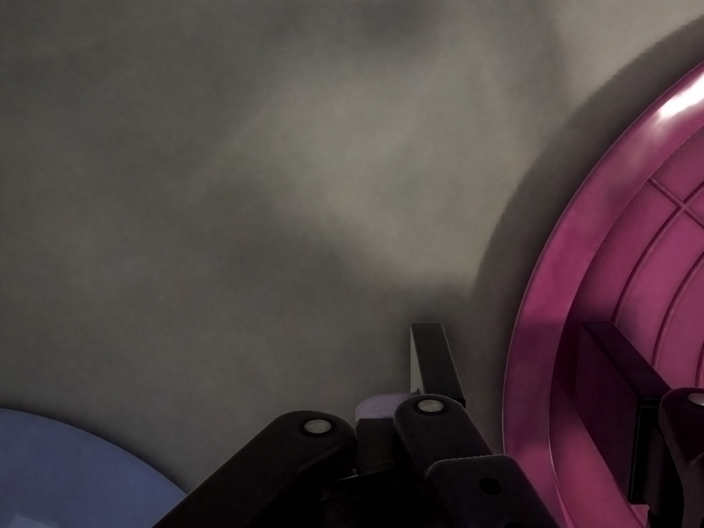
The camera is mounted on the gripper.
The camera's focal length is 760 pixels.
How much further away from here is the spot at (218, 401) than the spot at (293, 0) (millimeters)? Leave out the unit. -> 25
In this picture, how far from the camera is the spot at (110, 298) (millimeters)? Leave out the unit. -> 177
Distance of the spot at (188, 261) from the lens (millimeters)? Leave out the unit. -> 174
